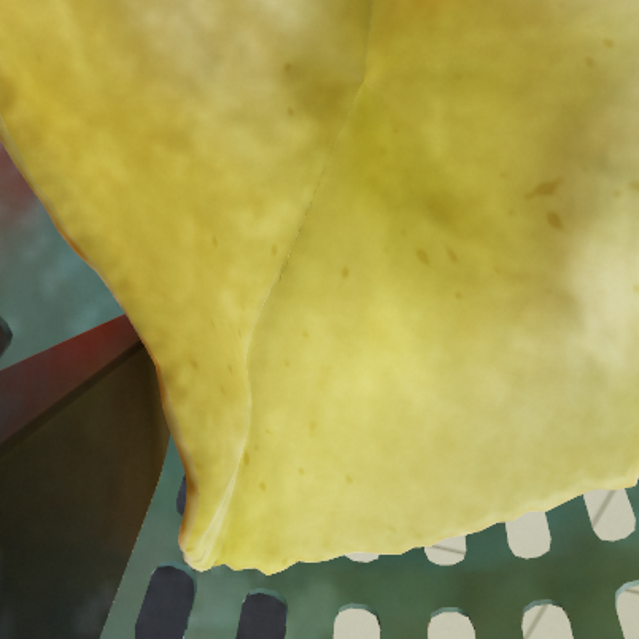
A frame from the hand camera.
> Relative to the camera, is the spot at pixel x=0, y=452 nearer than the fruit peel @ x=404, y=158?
yep
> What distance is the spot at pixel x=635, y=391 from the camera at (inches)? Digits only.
4.4
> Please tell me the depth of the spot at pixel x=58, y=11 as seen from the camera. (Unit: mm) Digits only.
98
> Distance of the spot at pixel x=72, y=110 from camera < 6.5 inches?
yep
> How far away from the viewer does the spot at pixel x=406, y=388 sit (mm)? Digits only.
122
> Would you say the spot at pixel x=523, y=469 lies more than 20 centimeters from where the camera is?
nope
